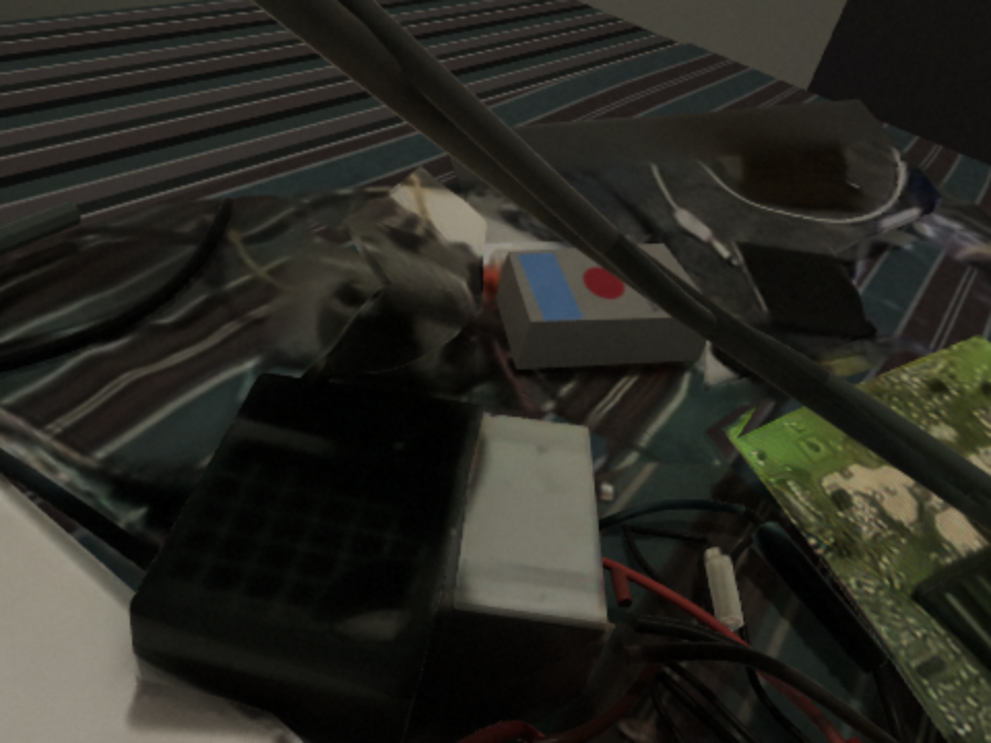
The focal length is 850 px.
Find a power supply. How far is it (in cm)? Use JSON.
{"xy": [473, 494], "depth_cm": 27.8}
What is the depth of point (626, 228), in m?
0.535
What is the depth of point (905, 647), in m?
0.298
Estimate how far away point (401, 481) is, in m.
0.259
